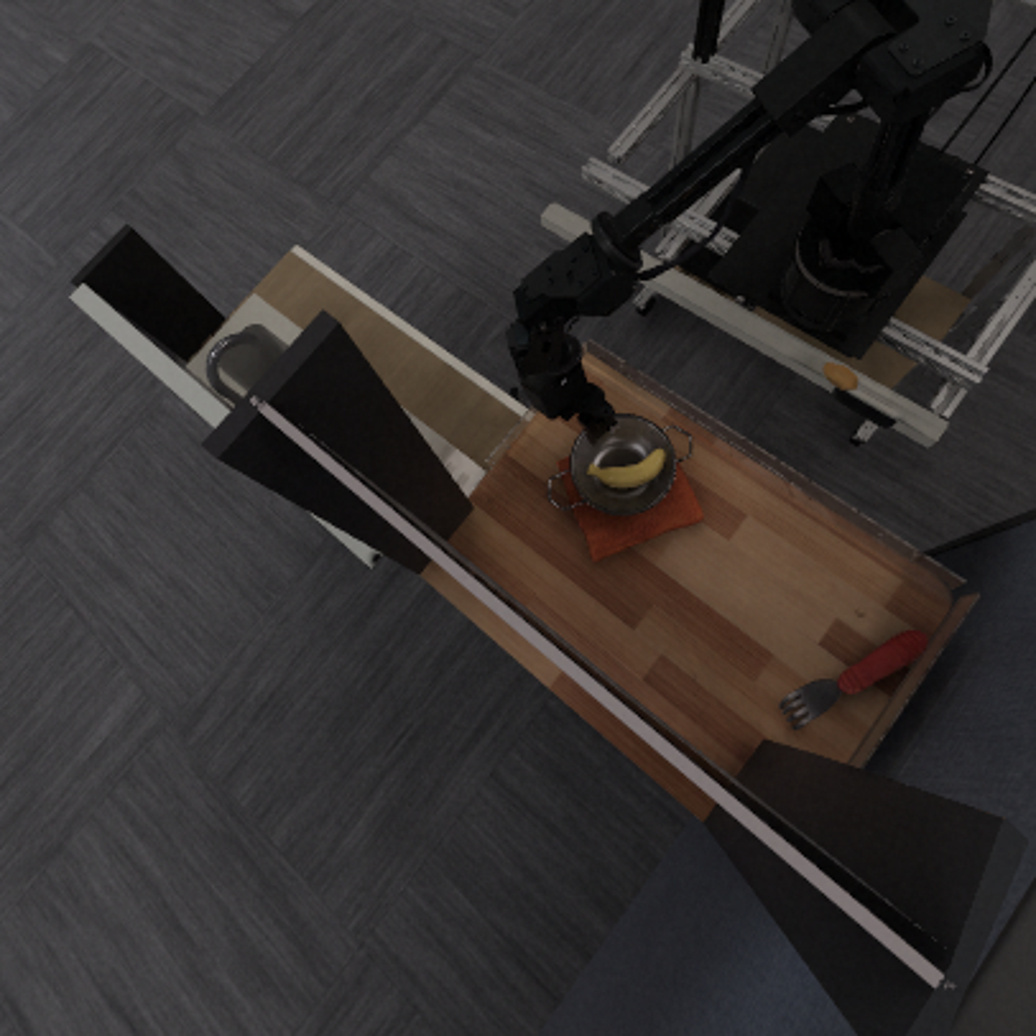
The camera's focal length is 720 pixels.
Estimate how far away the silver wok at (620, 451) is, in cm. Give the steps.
True size ≈ 9.8 cm
Edges: (614, 515), (625, 413)
Apparent size = √((625 - 614)² + (515 - 413)²) = 103 px
Distance from the camera = focal length × true size / apparent size = 720 × 9.8 / 103 = 68.5 cm
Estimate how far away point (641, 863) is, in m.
1.113
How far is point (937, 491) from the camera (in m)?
1.209
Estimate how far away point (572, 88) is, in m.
1.626
